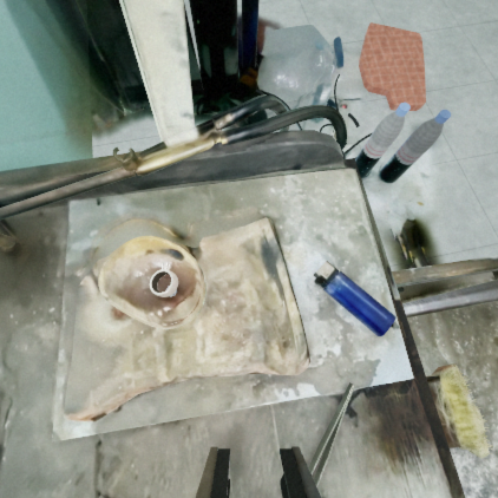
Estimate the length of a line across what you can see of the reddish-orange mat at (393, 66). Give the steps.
True size: about 31.4 cm
Edge pixels: (359, 66), (424, 66)
Apparent size = 424 - 359 = 65 px
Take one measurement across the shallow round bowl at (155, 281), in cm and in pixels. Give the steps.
True size: about 8.9 cm
Edge pixels: (107, 257), (202, 305)
Apparent size = sqrt((202 - 107)^2 + (305 - 257)^2) = 106 px
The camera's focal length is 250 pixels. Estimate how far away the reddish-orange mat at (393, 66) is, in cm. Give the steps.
Depth = focal length * true size / apparent size = 250 * 31.4 / 65 = 120.8 cm
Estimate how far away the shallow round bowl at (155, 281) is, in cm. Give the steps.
Depth = focal length * true size / apparent size = 250 * 8.9 / 106 = 21.0 cm
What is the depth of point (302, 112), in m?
0.260
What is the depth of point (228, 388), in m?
0.220
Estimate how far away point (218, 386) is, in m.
0.221
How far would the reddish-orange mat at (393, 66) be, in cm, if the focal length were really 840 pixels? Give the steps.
Depth = focal length * true size / apparent size = 840 * 31.4 / 65 = 405.8 cm
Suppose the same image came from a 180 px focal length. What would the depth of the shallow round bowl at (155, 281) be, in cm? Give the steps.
Depth = focal length * true size / apparent size = 180 * 8.9 / 106 = 15.1 cm
